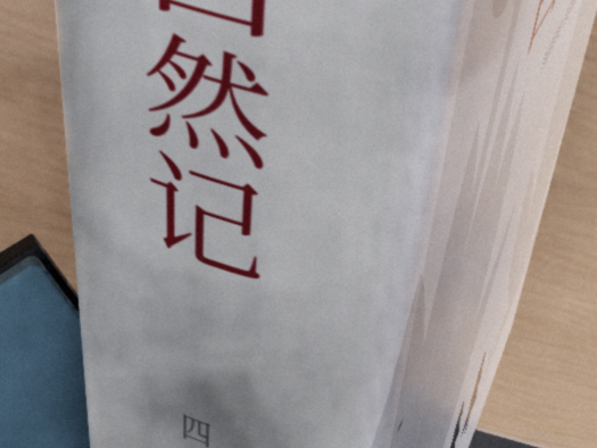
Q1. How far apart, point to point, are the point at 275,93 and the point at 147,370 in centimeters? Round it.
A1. ~4 centimeters.

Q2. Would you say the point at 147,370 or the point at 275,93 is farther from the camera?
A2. The point at 147,370.

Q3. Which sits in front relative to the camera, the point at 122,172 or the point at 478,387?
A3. The point at 122,172.

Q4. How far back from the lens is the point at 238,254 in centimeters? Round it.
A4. ~10 centimeters.

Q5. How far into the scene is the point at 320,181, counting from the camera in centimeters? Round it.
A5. ~9 centimeters.

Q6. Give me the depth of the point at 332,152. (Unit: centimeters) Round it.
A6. ~9 centimeters.

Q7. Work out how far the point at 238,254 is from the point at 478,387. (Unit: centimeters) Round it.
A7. ~14 centimeters.

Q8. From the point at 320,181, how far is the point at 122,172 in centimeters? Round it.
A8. ~2 centimeters.

